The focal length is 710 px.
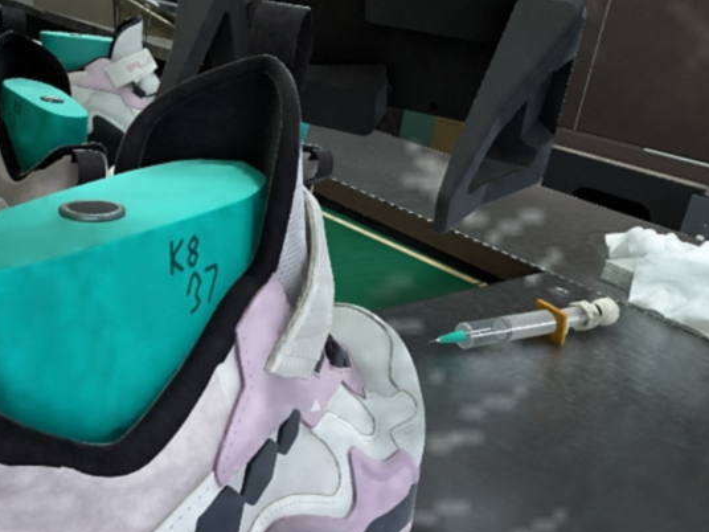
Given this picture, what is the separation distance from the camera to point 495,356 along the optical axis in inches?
17.63

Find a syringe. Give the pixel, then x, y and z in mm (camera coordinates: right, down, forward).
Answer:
[605,315], at (173, 35, 503)

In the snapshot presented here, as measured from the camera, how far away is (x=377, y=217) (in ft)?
2.515

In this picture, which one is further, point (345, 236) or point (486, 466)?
point (345, 236)

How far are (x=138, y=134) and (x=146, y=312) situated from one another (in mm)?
59

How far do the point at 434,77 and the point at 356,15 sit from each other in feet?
0.126

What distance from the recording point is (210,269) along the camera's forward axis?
0.151 metres

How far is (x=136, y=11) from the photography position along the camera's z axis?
4.871 ft

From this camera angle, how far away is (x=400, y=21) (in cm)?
24.9

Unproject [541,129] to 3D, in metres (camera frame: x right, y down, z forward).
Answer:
(0.064, -0.047, 0.251)

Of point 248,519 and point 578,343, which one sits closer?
point 248,519

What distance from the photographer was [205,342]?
14.9 centimetres

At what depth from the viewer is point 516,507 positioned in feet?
1.018

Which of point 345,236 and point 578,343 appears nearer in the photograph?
point 578,343

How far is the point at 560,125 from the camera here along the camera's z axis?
2.075m

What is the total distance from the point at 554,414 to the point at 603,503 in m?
0.073

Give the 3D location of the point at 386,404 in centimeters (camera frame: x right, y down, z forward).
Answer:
(1.2, 5.2, 26.6)

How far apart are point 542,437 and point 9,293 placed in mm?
312
